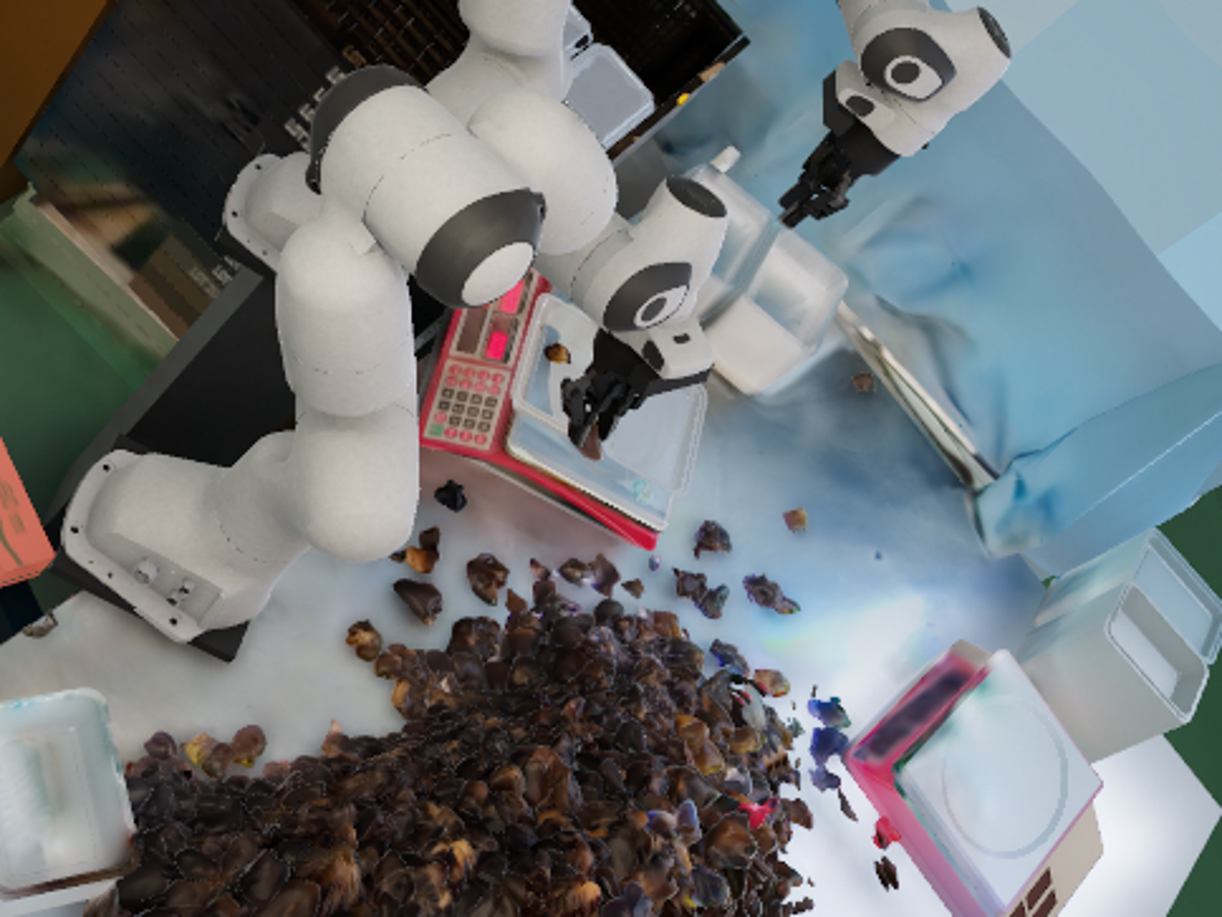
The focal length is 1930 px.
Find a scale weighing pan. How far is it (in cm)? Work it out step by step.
Location: (1001, 754)
Opposite edges: (944, 705), (1052, 853)
Apparent size = sqrt((1052 - 944)^2 + (853 - 705)^2) = 183 px
Real size: about 22.5 cm
Depth = focal length * real size / apparent size = 1930 * 22.5 / 183 = 237.3 cm
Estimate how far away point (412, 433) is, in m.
1.748
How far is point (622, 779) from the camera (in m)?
1.986
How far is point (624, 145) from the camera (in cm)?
236.2
